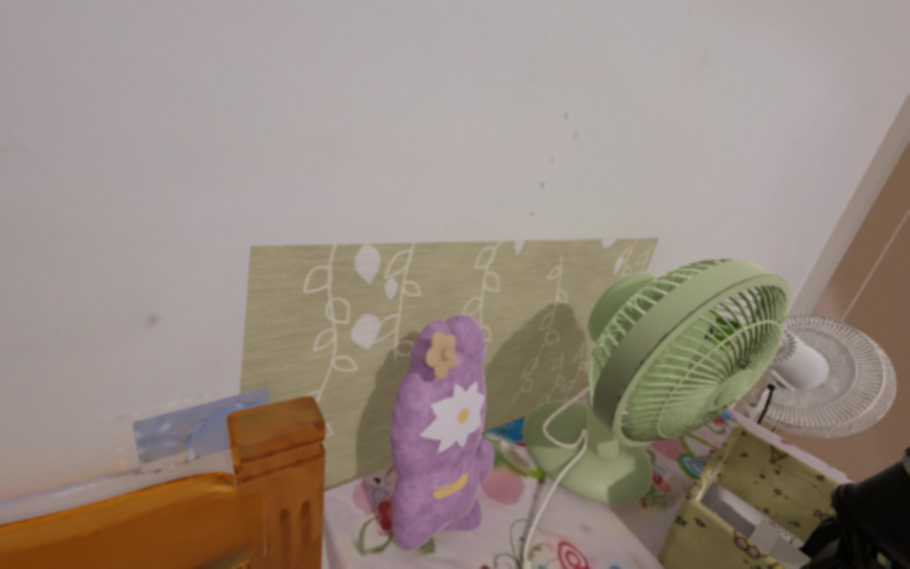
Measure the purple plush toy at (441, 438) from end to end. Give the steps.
True size ~ 21.7 cm
Opposite edges: (439, 320), (443, 530)
Size in the image = sqrt((443 - 439)**2 + (530 - 320)**2) = 210 px
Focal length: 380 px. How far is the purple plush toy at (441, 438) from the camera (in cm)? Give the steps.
Distance from the camera = focal length * true size / size in the image = 380 * 21.7 / 210 = 39.3 cm
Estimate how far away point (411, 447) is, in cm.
35.8
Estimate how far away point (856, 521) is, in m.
0.323
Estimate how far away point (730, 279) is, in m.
0.324
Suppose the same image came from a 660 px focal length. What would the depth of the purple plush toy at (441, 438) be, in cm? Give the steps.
Distance from the camera = focal length * true size / size in the image = 660 * 21.7 / 210 = 68.2 cm
